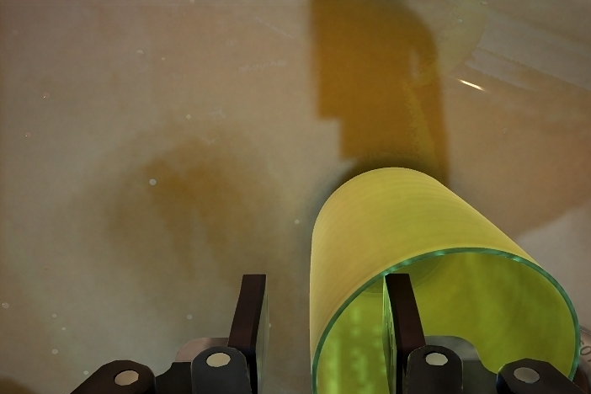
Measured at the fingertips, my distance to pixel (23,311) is 0.129 m.
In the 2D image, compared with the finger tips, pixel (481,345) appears lower.
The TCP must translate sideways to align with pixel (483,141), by 0.059 m right.
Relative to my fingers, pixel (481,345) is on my right.
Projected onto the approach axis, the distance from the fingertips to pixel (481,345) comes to 0.029 m.
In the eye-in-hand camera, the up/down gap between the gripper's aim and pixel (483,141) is 0.023 m up.
